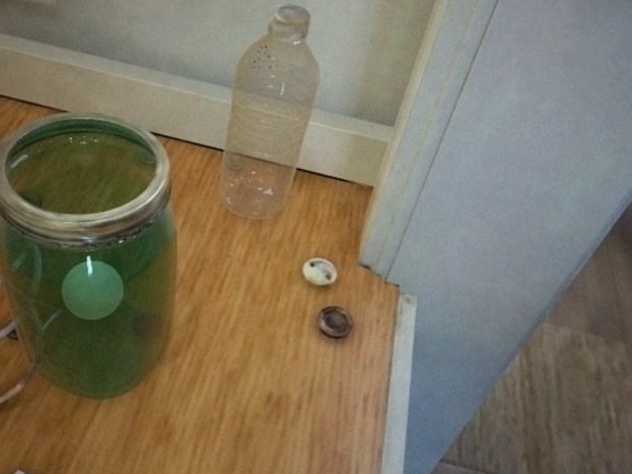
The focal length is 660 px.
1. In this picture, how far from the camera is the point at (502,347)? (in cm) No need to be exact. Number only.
58
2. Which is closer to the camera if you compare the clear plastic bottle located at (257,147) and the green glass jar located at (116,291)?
green glass jar
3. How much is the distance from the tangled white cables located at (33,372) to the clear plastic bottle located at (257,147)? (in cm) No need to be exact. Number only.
22
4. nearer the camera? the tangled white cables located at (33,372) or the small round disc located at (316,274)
tangled white cables
